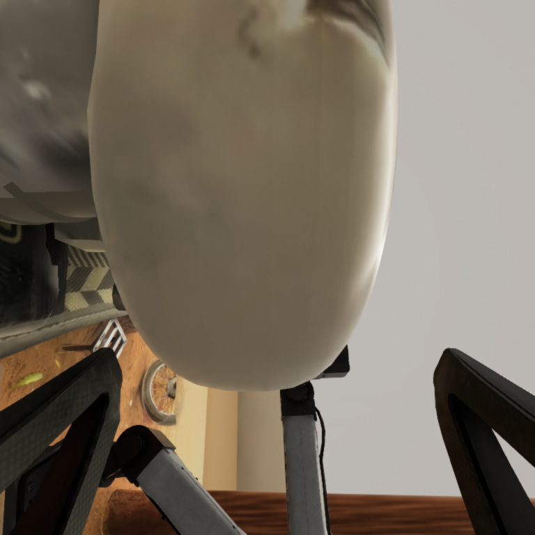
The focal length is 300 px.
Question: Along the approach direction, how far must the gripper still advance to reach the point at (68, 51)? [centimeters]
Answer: 2.4 cm

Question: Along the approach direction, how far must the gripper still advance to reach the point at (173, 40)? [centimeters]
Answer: 0.6 cm

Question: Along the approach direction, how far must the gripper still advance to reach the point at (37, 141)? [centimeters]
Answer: 2.4 cm

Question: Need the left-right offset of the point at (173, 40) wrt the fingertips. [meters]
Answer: 0.019 m left

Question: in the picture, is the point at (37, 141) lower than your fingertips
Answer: no

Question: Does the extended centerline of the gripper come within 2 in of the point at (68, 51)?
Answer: no

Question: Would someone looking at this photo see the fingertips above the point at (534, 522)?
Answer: yes

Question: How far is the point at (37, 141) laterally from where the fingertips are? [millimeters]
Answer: 63 mm left

